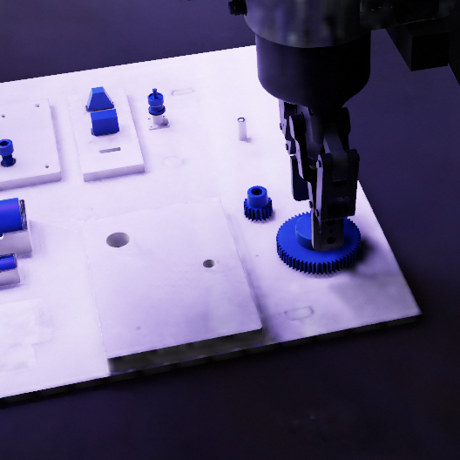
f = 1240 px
the small blue cylinder located at (153,103) z distance from camera: 102.6 cm
the small blue cylinder located at (153,103)–the small blue block located at (101,96) distance: 4.9 cm
object width the small blue gear located at (261,206): 2.1 cm
point-to-point distance the small blue gear located at (261,206)–the blue block located at (106,122): 16.6 cm
